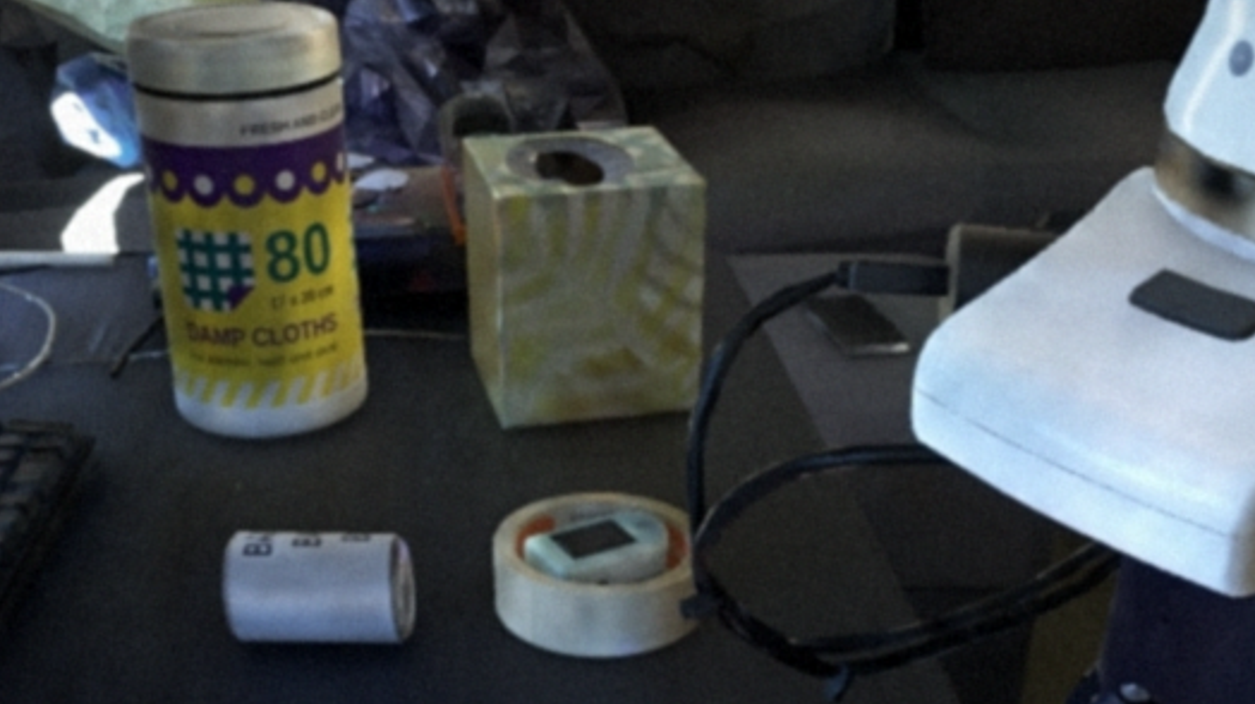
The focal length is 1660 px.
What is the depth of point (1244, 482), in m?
0.221
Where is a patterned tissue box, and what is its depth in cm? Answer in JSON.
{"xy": [587, 204], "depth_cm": 84.4}
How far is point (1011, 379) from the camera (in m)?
0.248
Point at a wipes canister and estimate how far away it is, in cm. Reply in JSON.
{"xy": [223, 266], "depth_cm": 84.5}
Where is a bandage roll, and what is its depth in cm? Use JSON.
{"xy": [307, 607], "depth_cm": 68.9}
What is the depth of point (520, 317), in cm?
86.7
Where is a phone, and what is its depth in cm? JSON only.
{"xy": [853, 319], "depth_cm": 180.3}
